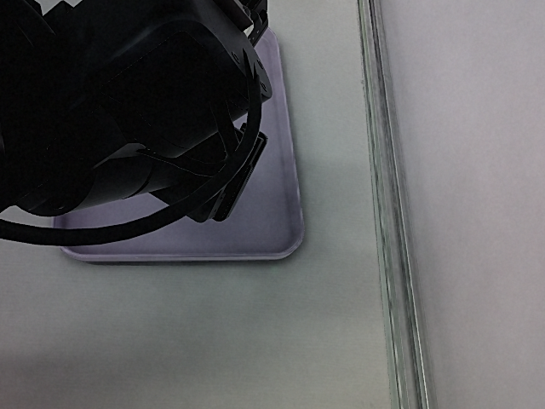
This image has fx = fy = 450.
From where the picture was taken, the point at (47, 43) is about 162 millimetres away.
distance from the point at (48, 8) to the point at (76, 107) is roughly 436 millimetres
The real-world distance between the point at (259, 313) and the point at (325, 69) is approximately 318 millimetres.
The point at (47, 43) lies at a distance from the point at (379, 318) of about 353 millimetres.
